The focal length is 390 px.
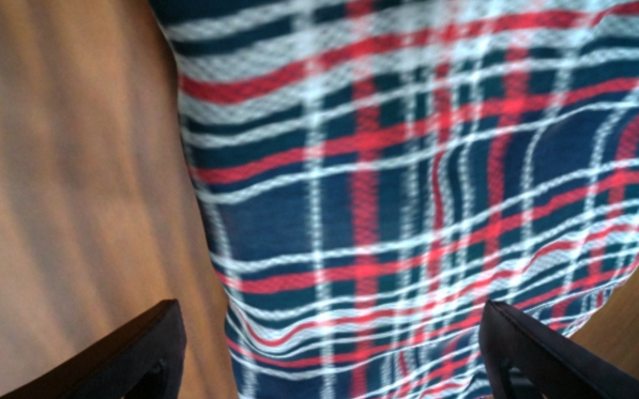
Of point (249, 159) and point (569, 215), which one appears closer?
point (249, 159)

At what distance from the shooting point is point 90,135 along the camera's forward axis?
0.316 feet

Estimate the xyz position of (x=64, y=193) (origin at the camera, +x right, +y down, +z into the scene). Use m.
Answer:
(-0.065, -0.002, 0.102)

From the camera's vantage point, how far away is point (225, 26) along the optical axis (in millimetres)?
66

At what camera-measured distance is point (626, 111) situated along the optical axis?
0.105m

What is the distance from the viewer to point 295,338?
11.7 centimetres

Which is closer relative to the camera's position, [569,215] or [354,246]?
[354,246]

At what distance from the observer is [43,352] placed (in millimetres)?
131

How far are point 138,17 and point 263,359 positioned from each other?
102 mm

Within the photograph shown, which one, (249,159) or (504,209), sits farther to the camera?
(504,209)

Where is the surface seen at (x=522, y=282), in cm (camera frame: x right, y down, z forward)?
(6.5, 2.7, 12.6)

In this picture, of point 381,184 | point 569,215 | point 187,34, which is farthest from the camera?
point 569,215

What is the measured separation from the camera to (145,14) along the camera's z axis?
0.281 ft

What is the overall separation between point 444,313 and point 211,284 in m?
0.079

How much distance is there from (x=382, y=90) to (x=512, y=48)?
0.033 meters

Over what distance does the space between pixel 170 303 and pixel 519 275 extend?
102 mm

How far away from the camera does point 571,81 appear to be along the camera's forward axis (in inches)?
3.61

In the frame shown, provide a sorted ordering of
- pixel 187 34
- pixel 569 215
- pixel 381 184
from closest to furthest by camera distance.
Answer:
pixel 187 34, pixel 381 184, pixel 569 215

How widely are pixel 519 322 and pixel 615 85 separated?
6.7cm

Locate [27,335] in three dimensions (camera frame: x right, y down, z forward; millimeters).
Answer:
(-90, 42, 124)

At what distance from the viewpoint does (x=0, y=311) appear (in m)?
0.116

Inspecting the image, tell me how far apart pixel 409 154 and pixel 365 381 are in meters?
0.089

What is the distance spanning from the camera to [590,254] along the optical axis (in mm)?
136
